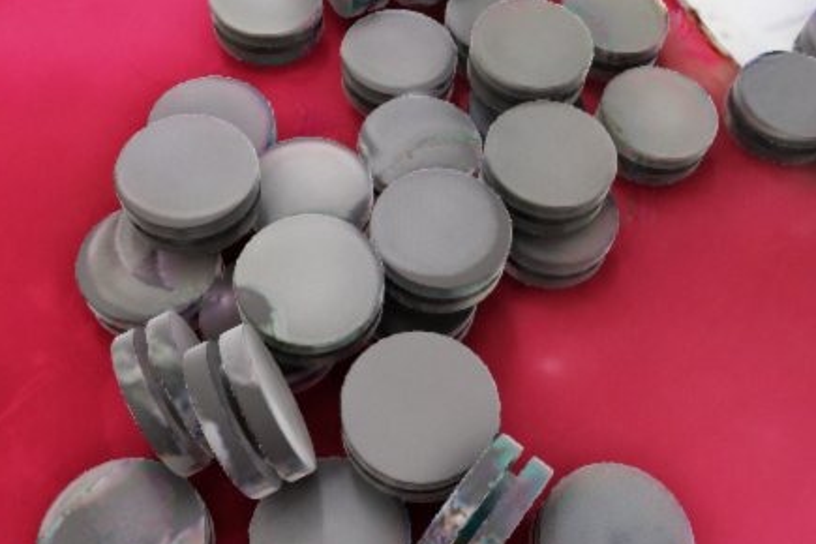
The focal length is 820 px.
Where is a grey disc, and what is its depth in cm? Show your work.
Location: (424, 413)
Edge pixels: (419, 332), (419, 498)
Size in pixels = 498 − 332 = 166 px
Real size ≈ 3.4 cm
Depth = focal length × real size / size in pixels = 820 × 3.4 / 166 = 16.8 cm
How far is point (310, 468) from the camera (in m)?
0.161
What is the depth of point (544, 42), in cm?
22.1
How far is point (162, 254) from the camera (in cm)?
19.6
